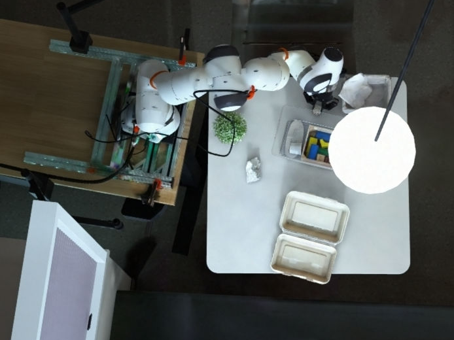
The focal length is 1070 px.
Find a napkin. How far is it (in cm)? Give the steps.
Pixel: (355, 93)
Edges: (348, 103), (364, 75)
Size in the image = √((364 - 348)² + (103 - 75)²) = 32 px
Physical size ≈ 12.3 cm
Depth = focal length × physical size / size in the image = 1070 × 12.3 / 32 = 411.3 cm
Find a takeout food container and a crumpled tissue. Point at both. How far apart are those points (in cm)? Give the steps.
Takeout food container: pixel (301, 230), depth ≈ 399.7 cm
Crumpled tissue: pixel (250, 173), depth ≈ 403.0 cm
Difference across the image ≈ 28.5 cm
Depth difference = 403.0 - 399.7 = 3.3 cm
Straight-line distance = √(difference across the image² + depth difference²) = √(28.5² + 3.3²) = 28.7 cm
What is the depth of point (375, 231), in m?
4.007
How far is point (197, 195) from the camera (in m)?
4.697
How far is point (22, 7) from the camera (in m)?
4.961
